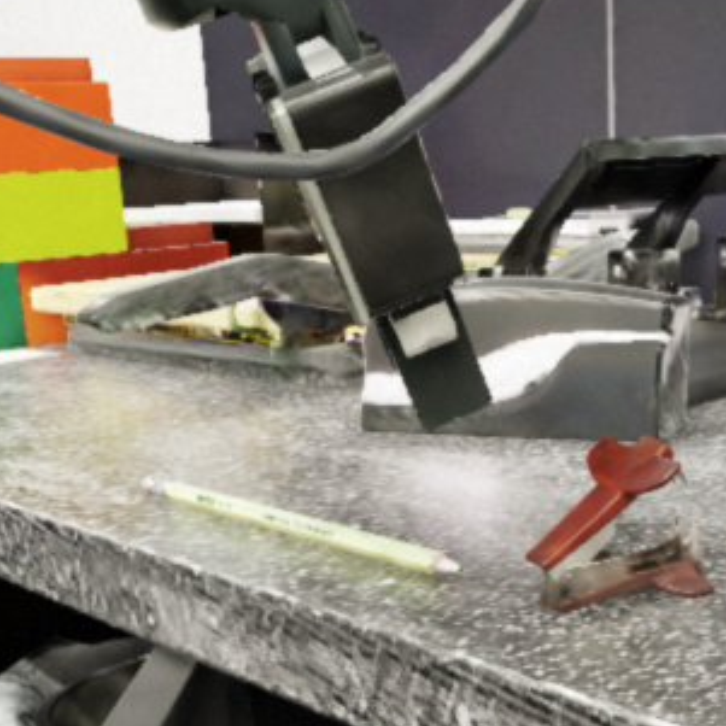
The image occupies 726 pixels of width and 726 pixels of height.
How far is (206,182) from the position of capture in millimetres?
1424

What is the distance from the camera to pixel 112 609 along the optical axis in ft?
1.605

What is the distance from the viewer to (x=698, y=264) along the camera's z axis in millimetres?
1008

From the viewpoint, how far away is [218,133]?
1.471m

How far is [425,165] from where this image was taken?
318 mm

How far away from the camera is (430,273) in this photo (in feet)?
1.087

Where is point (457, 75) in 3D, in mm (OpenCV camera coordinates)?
(21, -62, 290)

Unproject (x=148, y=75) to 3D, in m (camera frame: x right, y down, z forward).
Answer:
(-0.242, -0.323, 1.558)

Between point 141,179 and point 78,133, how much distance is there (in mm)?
1126

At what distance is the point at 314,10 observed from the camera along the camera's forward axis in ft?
1.094

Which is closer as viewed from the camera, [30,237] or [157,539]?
[157,539]

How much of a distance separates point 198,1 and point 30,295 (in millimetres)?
730

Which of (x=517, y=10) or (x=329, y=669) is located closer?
(x=517, y=10)

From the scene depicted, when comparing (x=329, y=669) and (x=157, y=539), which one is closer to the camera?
(x=329, y=669)

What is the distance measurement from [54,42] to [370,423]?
1211 mm

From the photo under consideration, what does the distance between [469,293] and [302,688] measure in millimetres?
252

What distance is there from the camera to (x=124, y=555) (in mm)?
475

